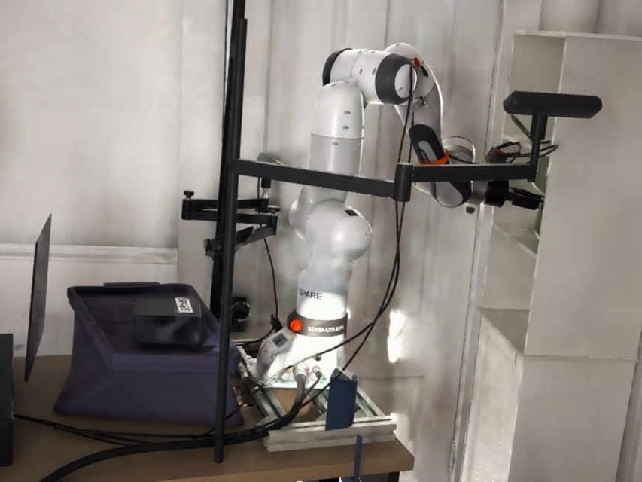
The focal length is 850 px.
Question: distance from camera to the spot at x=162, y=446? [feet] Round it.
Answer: 5 ft.

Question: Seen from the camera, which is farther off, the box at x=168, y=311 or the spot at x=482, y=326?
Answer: The spot at x=482, y=326.

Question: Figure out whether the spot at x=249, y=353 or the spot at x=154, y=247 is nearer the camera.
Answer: The spot at x=249, y=353.

